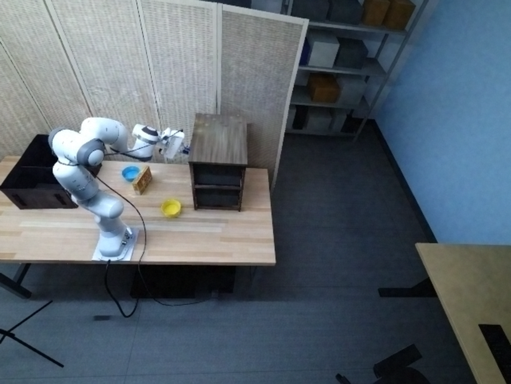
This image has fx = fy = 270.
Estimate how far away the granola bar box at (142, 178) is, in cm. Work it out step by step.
Real span ≈ 17.8 cm
Endpoints: (134, 191), (150, 168)
Span in pixels = √((150 - 134)² + (191 - 168)²) = 28 px
Depth = focal length · real span / span in pixels = 270 · 17.8 / 28 = 171.6 cm
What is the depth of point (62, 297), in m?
2.042
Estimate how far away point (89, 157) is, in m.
1.001
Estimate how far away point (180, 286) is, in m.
2.103
